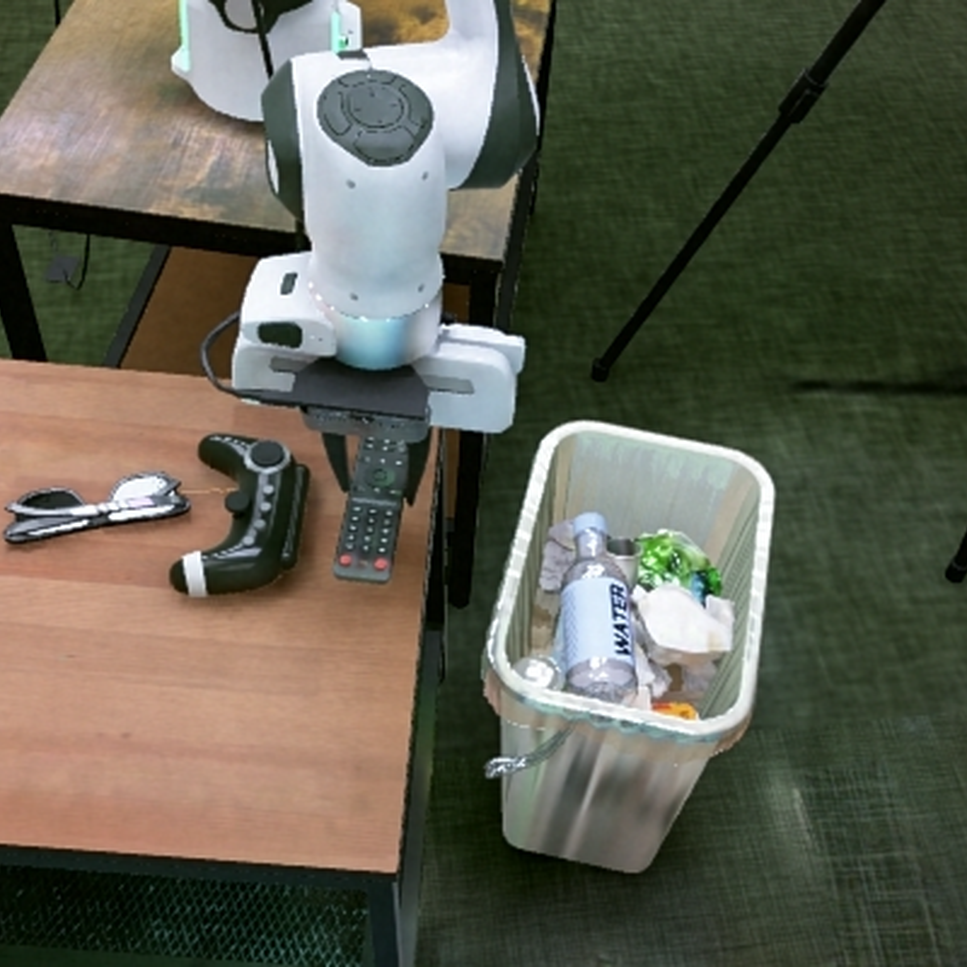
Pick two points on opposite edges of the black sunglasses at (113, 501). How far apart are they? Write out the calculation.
Actual span: about 12.9 cm
Edges: (14, 519), (175, 491)
Apparent span = sqrt((175 - 14)^2 + (519 - 491)^2) = 163 px
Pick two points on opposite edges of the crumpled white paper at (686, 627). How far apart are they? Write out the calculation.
Actual span: about 7.0 cm
Edges: (684, 589), (688, 664)
Apparent span = sqrt((688 - 684)^2 + (664 - 589)^2) = 75 px
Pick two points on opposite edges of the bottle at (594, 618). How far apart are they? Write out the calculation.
Actual span: about 6.2 cm
Edges: (563, 620), (630, 616)
Apparent span = sqrt((630 - 563)^2 + (620 - 616)^2) = 67 px
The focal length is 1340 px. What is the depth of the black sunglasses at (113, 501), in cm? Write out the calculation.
Distance = focal length * actual span / apparent span = 1340 * 12.9 / 163 = 106.0 cm
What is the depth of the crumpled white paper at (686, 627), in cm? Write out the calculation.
Distance = focal length * actual span / apparent span = 1340 * 7.0 / 75 = 125.1 cm
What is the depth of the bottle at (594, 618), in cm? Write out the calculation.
Distance = focal length * actual span / apparent span = 1340 * 6.2 / 67 = 124.0 cm
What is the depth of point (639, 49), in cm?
246.7
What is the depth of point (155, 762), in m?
0.96
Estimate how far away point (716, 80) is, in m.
2.42
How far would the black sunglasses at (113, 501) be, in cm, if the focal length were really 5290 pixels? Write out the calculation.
Distance = focal length * actual span / apparent span = 5290 * 12.9 / 163 = 418.7 cm
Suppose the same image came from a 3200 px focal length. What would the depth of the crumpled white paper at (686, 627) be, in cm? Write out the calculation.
Distance = focal length * actual span / apparent span = 3200 * 7.0 / 75 = 298.7 cm
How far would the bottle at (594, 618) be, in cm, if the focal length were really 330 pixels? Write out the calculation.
Distance = focal length * actual span / apparent span = 330 * 6.2 / 67 = 30.5 cm
